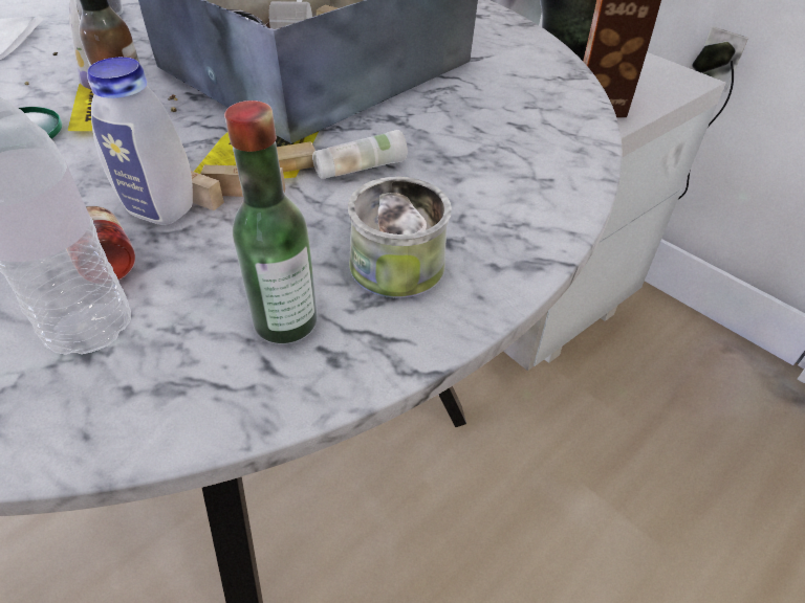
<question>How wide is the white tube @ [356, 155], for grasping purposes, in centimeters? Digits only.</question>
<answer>2.9</answer>
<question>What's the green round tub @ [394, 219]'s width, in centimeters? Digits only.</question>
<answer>7.6</answer>
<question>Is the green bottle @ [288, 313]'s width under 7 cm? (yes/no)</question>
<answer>yes</answer>
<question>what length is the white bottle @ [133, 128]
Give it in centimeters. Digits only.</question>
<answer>11.6</answer>
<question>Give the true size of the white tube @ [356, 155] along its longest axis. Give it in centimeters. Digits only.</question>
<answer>7.6</answer>
